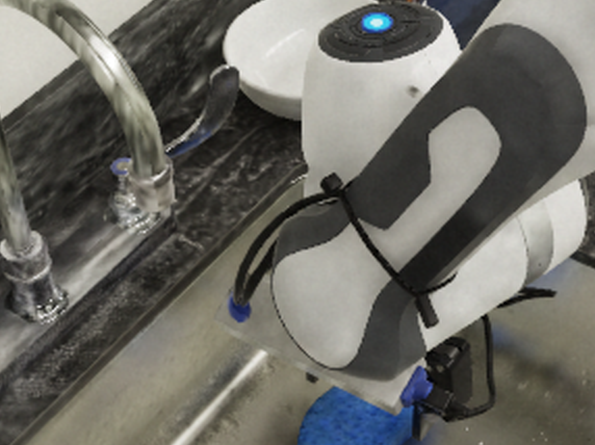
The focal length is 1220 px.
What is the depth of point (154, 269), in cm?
87.7
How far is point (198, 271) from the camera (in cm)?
88.1
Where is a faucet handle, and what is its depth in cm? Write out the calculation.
Position in the image: (223, 90)
Edge pixels: (180, 155), (237, 68)
Apparent size = sqrt((237 - 180)^2 + (155 - 68)^2) = 104 px
True size: about 7.4 cm
Distance = focal length * true size / apparent size = 1220 * 7.4 / 104 = 86.8 cm
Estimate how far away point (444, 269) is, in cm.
54.3
